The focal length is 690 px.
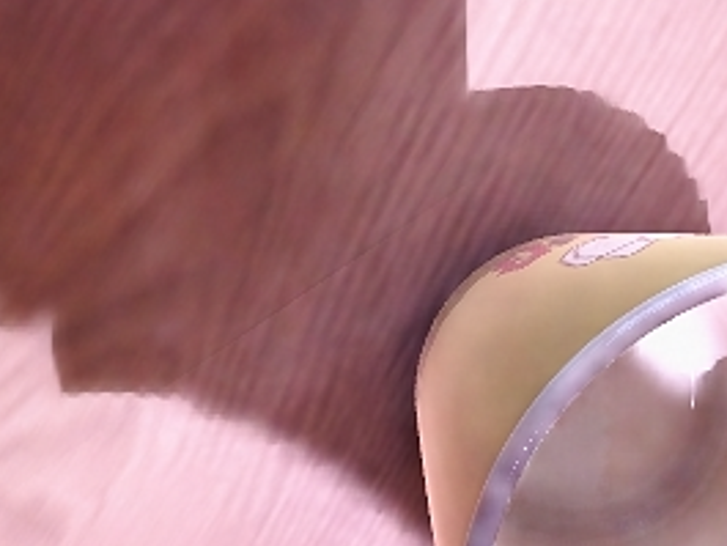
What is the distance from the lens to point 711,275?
2.85 inches

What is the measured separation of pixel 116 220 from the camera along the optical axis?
0.146m

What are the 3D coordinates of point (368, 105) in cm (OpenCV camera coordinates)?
(0.1, -3.6, 14.5)

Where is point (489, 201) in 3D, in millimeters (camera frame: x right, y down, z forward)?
(28, -16, 149)

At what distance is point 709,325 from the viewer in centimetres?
14.5

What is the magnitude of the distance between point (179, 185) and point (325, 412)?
59 mm

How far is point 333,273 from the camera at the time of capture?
150mm

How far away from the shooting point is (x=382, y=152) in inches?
5.77

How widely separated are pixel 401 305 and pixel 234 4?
0.238 feet

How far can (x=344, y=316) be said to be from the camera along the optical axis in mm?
151

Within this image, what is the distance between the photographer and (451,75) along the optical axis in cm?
14.5

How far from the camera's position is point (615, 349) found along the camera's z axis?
2.86 inches

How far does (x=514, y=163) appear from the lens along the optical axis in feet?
0.487

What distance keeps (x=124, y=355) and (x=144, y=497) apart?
0.107 feet

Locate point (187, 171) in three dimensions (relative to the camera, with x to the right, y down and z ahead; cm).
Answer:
(-3.7, -2.2, 14.5)
